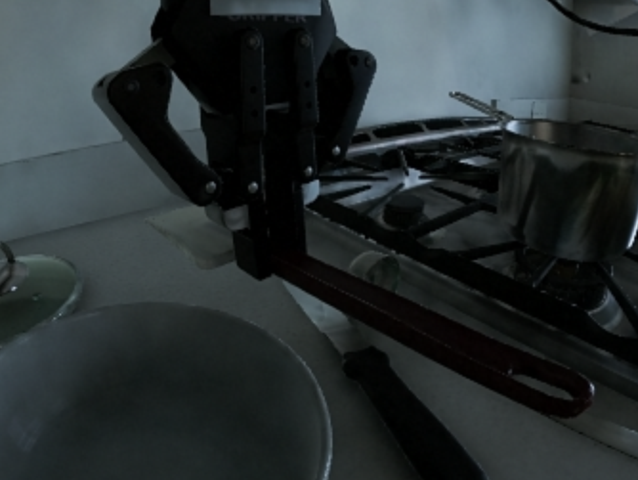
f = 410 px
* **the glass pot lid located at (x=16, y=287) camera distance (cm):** 28.9
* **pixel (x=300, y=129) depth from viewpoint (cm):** 16.3
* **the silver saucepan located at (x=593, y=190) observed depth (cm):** 27.6
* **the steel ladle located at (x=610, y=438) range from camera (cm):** 18.6
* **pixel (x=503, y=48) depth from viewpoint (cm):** 97.8
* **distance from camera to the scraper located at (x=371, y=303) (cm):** 15.0
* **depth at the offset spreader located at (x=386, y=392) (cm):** 22.8
